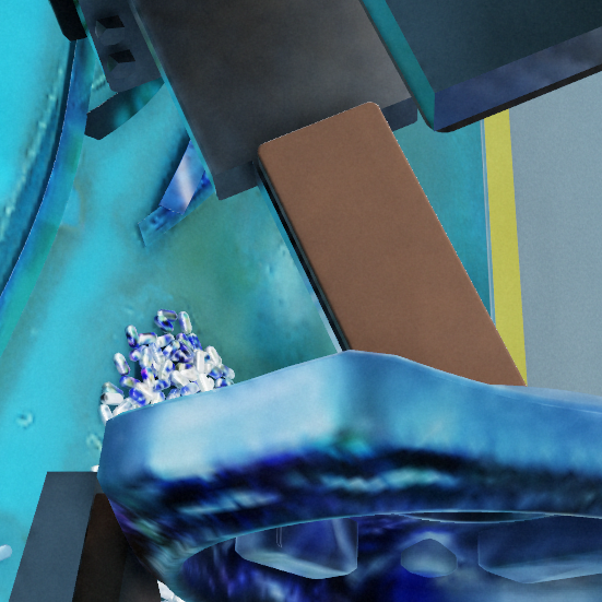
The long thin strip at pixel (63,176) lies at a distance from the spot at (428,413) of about 15.5 inches.
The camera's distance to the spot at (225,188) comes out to 6.6 inches.
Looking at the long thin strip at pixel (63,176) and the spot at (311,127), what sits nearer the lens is the spot at (311,127).
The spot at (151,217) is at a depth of 19.0 inches.
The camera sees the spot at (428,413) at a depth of 3.2 inches.
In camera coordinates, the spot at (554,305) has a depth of 77.6 inches.
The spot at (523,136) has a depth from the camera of 81.3 inches.
